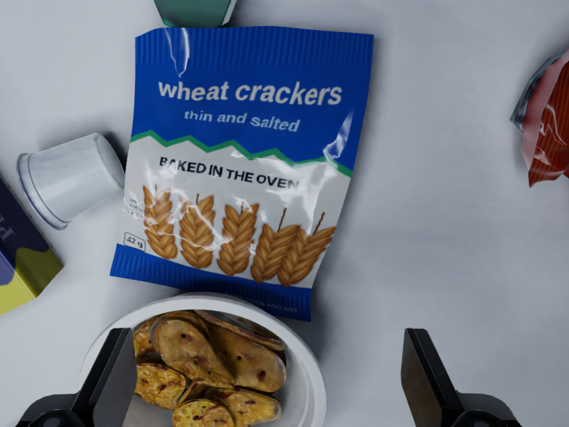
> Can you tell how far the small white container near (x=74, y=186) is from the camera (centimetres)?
29.7
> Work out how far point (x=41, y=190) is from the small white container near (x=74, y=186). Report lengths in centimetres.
1.7
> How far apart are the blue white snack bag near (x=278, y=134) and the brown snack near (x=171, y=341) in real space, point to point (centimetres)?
14.9
